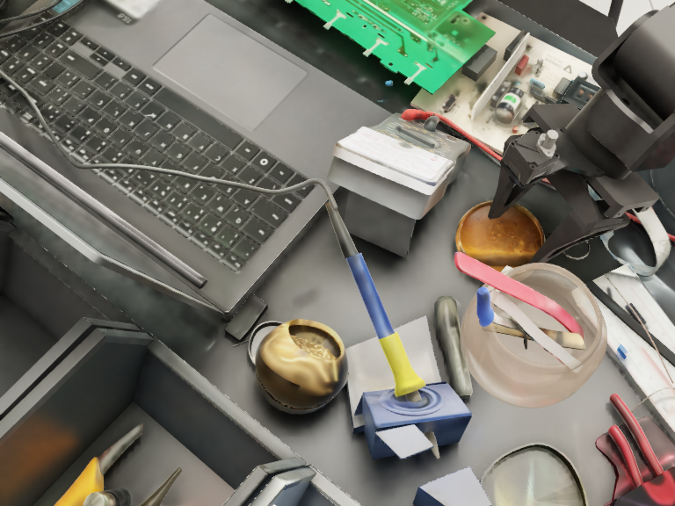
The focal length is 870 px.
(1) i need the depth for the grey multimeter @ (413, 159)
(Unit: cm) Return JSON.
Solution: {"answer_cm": 66.0}
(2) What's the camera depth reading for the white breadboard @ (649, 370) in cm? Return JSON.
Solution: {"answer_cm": 67.4}
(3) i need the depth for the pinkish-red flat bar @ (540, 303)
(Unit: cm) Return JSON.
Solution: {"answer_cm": 65.0}
